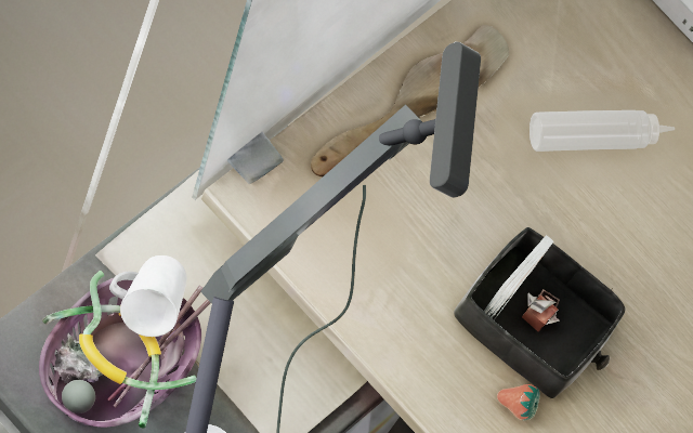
Q1. camera to the white book located at (x=510, y=286) distance pls
Say it as you would aloud.
A1. three hundred thirty-one centimetres

Q2. distance from camera to the grey-green ball located at (x=78, y=402)? Say it as you would aloud.
A2. three hundred thirty-four centimetres

Q3. Find the distance between the translucent white squeeze bottle located at (x=541, y=131) and the camera. Say it as you would aloud.
A3. three hundred forty-six centimetres

Q4. In this photo, does the strawberry located at (x=513, y=401) lie less than 200 centimetres from the point the shot was taken from?
A4. no

Q5. depth of the chopstick located at (x=171, y=337)
Say it as you would aloud.
A5. three hundred thirty-nine centimetres

